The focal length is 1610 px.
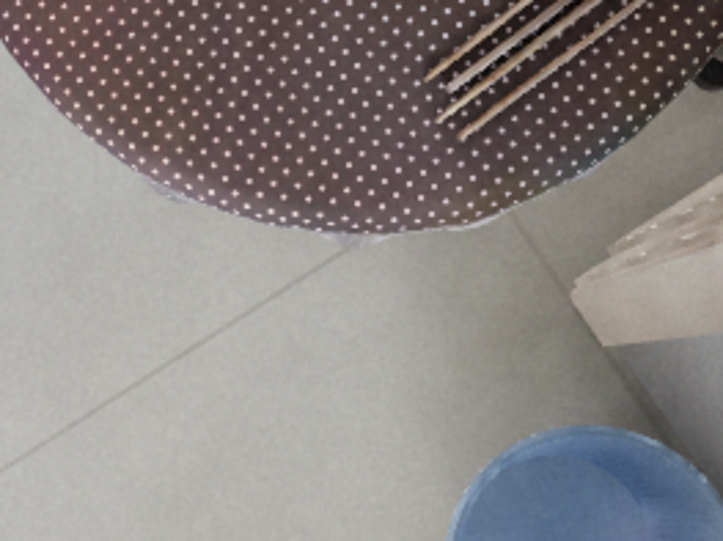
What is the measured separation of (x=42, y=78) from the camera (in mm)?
1103

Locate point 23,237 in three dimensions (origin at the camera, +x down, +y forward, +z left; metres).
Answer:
(-0.037, 1.815, 0.387)

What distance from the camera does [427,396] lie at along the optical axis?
1813 mm

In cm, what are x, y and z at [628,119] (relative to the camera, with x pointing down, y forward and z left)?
(-10.2, 111.0, -17.6)

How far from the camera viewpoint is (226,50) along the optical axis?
110.3 centimetres

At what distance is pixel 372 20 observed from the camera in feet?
3.64

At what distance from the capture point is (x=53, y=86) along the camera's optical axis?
1102 mm

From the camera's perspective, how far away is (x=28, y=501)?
5.893 feet

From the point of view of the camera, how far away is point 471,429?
1.81 meters

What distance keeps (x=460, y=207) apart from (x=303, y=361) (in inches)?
28.91

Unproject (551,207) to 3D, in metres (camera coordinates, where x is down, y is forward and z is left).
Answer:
(-0.071, 1.830, -0.207)

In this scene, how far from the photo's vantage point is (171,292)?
1.81 meters

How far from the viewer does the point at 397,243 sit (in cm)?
182.4
